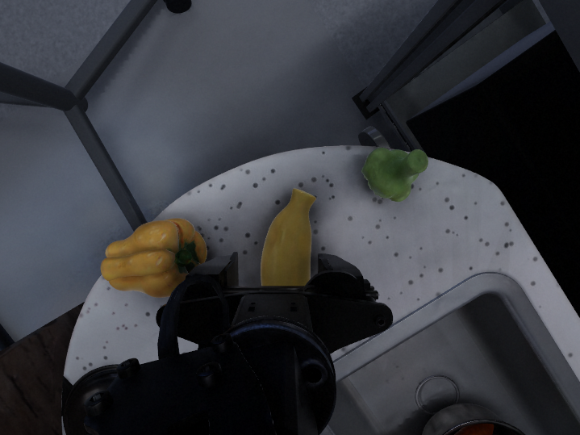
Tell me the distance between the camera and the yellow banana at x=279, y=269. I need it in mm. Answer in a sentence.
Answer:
The camera is 188 mm from the yellow banana at x=279, y=269.
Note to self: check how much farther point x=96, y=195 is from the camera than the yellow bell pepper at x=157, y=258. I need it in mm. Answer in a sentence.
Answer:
Point x=96, y=195 is farther by 603 mm.
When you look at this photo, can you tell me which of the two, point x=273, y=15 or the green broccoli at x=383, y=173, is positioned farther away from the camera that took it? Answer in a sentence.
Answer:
Point x=273, y=15 is further.
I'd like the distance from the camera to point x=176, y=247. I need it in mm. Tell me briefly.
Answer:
184 mm, roughly.
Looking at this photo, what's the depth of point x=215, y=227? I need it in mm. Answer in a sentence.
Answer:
The camera is 219 mm from point x=215, y=227.
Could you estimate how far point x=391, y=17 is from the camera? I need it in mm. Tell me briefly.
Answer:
About 715 mm.
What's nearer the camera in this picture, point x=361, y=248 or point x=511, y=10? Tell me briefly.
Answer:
Point x=361, y=248, it seems.
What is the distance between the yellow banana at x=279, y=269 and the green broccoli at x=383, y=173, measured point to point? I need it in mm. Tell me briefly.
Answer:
~87 mm
